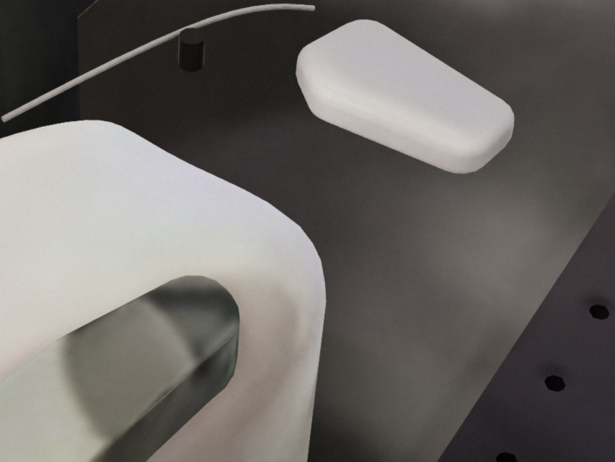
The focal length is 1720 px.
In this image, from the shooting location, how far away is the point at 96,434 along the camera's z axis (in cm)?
26.1

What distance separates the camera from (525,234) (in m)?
0.43

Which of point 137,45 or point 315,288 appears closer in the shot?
point 315,288

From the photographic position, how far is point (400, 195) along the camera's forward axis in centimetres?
44.0

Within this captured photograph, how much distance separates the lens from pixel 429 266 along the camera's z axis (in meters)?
0.42

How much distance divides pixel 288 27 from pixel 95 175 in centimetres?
18.9

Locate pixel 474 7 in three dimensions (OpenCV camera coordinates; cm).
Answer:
(4.8, -6.5, 49.7)

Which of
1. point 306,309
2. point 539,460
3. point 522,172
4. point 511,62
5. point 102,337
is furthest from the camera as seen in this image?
point 511,62

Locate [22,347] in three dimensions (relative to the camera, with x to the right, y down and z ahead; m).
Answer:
(-0.046, 0.019, 0.275)

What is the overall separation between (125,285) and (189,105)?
17.8 centimetres

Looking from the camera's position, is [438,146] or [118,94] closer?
[438,146]

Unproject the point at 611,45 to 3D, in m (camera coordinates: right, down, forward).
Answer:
(0.087, -0.053, 0.489)

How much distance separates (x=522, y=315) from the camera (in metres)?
0.41

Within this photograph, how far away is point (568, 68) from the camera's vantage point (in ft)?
1.58

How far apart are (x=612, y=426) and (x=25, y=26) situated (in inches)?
5.93

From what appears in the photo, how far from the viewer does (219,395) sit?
0.28m

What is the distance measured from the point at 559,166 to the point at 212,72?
97 mm

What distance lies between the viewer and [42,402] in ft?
0.87

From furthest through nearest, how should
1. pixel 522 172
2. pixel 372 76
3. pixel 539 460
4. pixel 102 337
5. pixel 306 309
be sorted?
pixel 522 172 > pixel 539 460 > pixel 372 76 > pixel 306 309 > pixel 102 337

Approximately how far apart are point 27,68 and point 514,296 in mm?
136

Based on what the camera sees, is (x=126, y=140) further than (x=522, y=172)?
No

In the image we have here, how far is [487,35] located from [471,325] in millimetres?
111

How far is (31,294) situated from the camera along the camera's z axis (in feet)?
0.93
